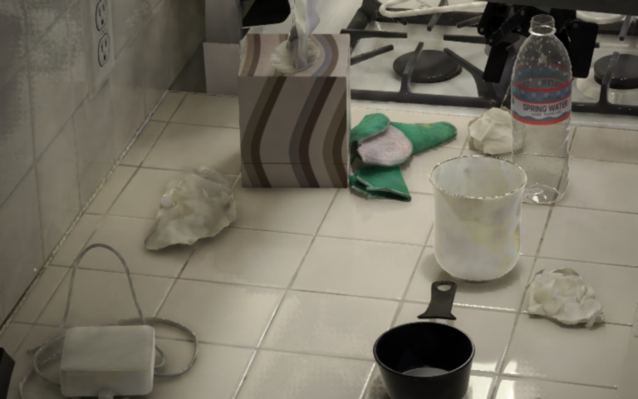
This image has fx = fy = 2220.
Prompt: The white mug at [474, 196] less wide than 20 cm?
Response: yep

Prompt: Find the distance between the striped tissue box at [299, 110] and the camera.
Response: 227 cm

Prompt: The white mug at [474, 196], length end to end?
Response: 13 cm

